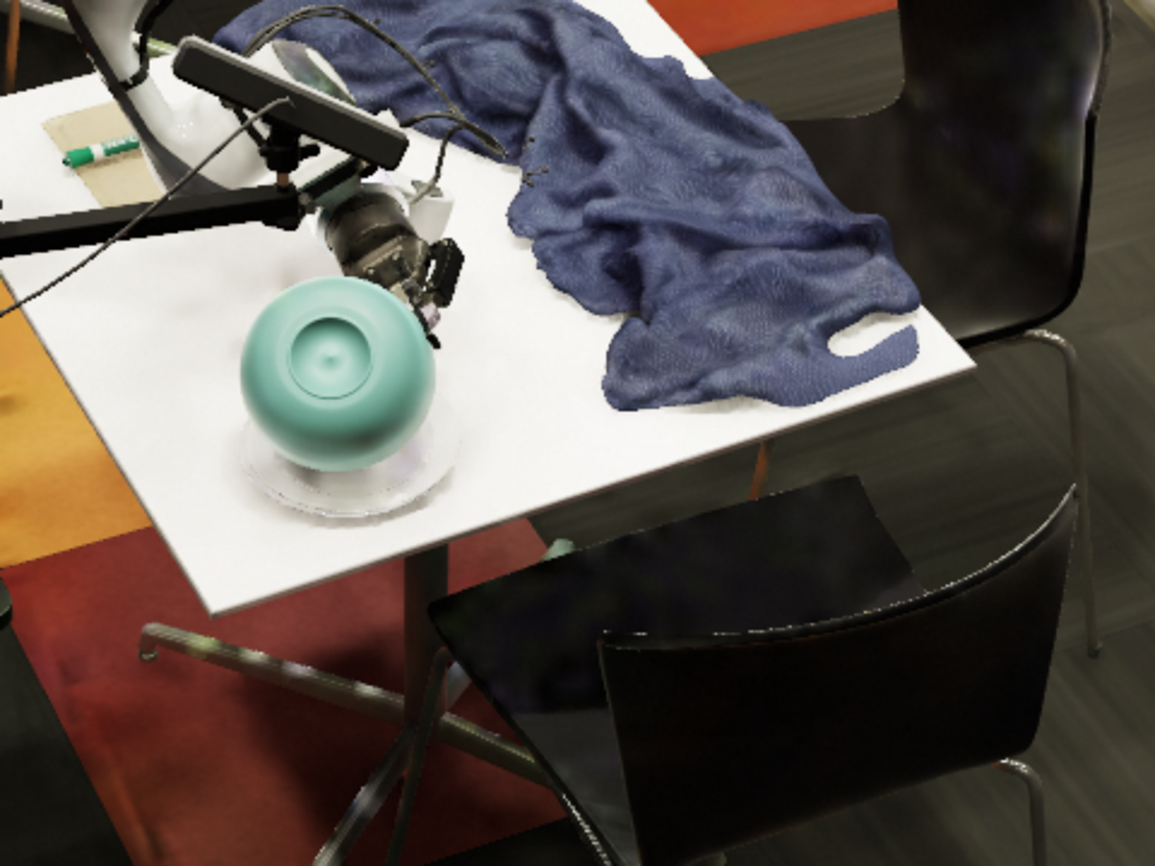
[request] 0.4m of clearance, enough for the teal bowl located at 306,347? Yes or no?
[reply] yes
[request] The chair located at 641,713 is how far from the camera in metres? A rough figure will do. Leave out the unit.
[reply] 2.8
